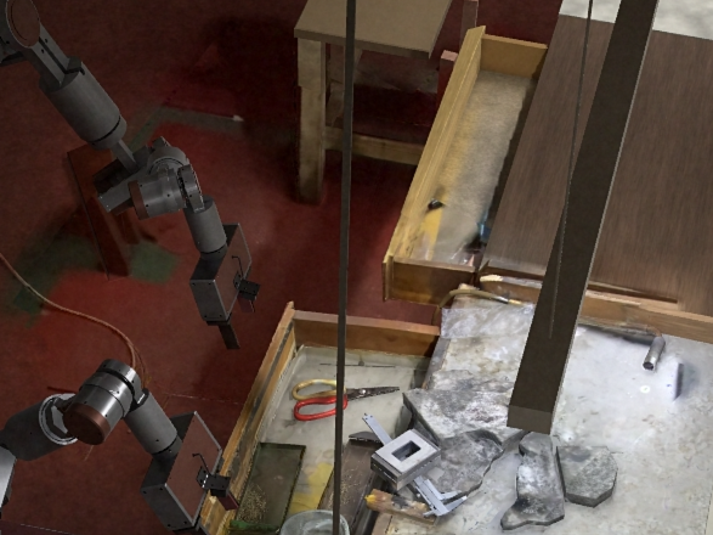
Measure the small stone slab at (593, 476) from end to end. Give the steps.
Real size ≈ 8.9 cm
Edge pixels: (560, 475), (615, 477)
Apparent size = √((615 - 560)² + (477 - 475)²) = 55 px
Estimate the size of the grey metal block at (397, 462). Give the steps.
Real size ≈ 9.9 cm
Edge pixels: (379, 475), (430, 441)
Apparent size = √((430 - 379)² + (475 - 441)²) = 61 px
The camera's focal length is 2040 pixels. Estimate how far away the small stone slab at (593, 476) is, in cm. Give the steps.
Depth = focal length · real size / apparent size = 2040 · 8.9 / 55 = 330.1 cm
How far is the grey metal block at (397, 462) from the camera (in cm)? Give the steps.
Depth = focal length · real size / apparent size = 2040 · 9.9 / 61 = 331.1 cm
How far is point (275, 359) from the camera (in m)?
3.509
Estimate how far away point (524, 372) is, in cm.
231.7
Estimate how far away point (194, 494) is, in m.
2.874
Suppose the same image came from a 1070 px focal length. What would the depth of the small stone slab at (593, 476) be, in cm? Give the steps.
Depth = focal length · real size / apparent size = 1070 · 8.9 / 55 = 173.1 cm
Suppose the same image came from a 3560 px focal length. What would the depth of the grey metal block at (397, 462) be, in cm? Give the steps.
Depth = focal length · real size / apparent size = 3560 · 9.9 / 61 = 577.8 cm
